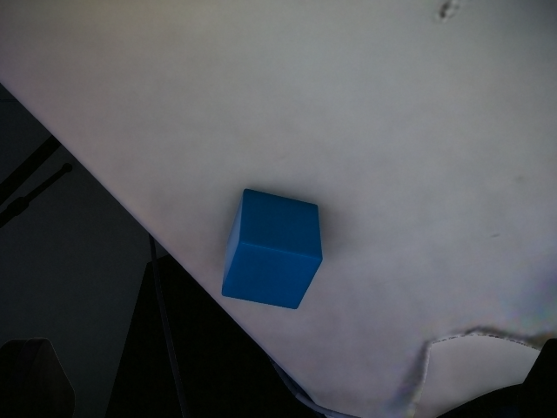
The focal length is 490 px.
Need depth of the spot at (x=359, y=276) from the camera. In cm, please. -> Around 36.7 centimetres
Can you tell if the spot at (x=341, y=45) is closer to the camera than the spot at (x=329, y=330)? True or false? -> True
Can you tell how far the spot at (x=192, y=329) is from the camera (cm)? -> Around 109.6 centimetres
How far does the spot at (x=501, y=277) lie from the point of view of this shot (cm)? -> Around 35.5 centimetres
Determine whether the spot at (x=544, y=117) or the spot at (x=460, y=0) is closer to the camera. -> The spot at (x=460, y=0)
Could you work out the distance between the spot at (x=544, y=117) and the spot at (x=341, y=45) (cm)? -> Around 12.5 centimetres
